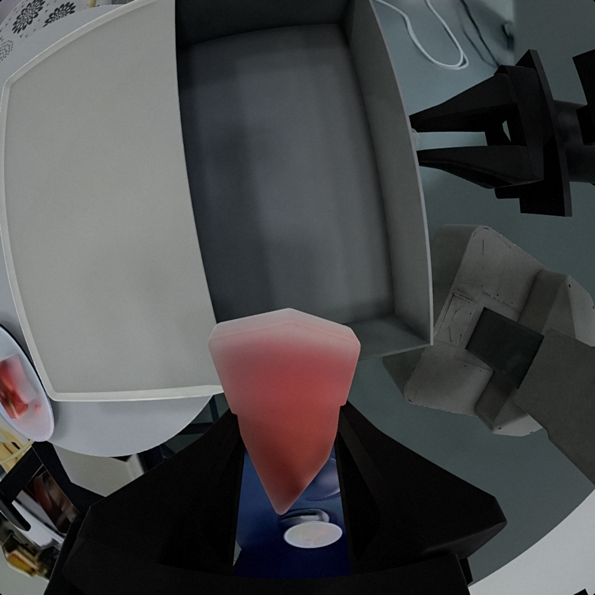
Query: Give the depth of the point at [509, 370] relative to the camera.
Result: 49.0 cm
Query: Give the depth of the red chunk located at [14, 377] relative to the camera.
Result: 19.1 cm
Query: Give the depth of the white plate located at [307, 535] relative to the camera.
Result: 60.8 cm
